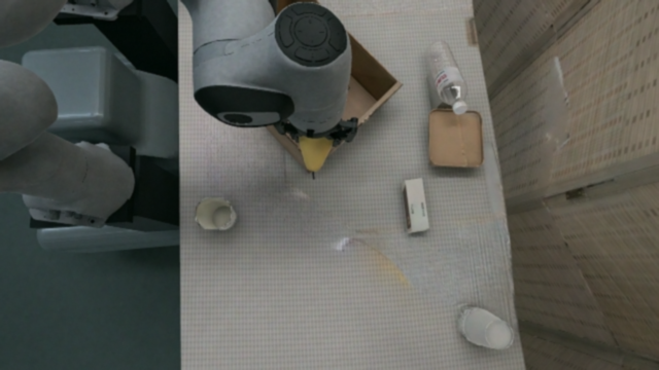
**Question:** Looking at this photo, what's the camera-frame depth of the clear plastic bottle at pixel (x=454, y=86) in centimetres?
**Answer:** It's roughly 77.5 centimeters from the lens.

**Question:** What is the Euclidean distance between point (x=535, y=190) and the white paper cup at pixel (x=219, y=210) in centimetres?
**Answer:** I'd say 76.1 centimeters.

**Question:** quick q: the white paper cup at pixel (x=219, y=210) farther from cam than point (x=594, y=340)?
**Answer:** No.

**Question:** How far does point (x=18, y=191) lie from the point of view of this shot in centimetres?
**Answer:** Its depth is about 57.9 centimeters.

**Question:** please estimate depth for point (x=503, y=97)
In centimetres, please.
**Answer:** 137.0 centimeters or so.

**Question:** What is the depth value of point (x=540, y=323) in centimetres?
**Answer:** It's 124.5 centimeters away.

